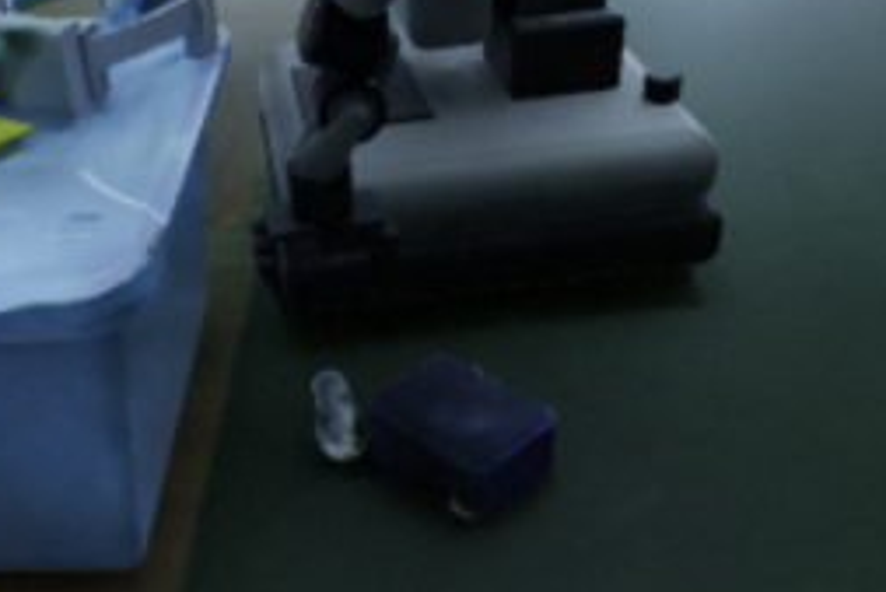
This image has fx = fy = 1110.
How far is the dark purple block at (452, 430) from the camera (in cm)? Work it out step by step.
Physical size: about 16.3 cm
Endpoints: (383, 389), (535, 480)
Size in pixels = sqrt((535 - 383)^2 + (480 - 389)^2) = 177 px
Depth = focal length * physical size / size in pixels = 1110 * 16.3 / 177 = 102.2 cm
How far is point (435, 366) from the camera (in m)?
1.08
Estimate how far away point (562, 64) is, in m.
1.26
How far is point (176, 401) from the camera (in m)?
1.13
